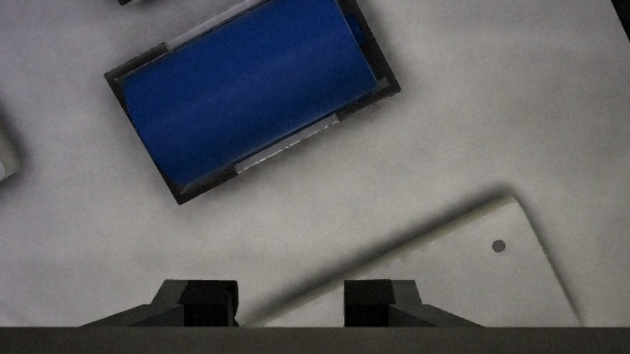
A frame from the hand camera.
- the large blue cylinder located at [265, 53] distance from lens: 21 cm
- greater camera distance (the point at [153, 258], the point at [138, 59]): the point at [153, 258]
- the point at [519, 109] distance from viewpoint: 24 cm
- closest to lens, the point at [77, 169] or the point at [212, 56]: the point at [212, 56]
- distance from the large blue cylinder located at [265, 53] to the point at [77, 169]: 7 cm
